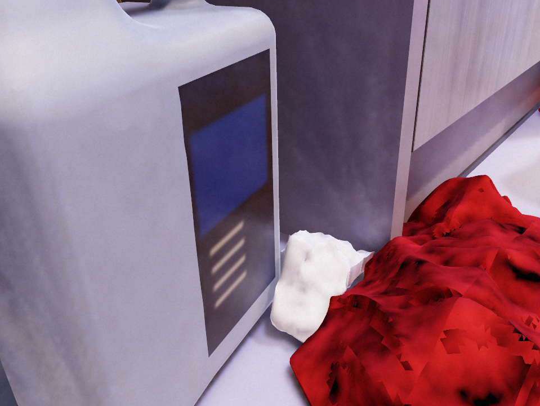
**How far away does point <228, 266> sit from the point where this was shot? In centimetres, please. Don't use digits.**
twenty-eight centimetres

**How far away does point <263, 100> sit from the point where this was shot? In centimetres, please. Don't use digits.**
twenty-eight centimetres

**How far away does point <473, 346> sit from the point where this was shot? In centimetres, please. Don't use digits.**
twenty-four centimetres

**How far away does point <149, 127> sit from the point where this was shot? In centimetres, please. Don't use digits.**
twenty centimetres

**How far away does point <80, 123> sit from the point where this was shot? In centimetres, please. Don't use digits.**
seventeen centimetres

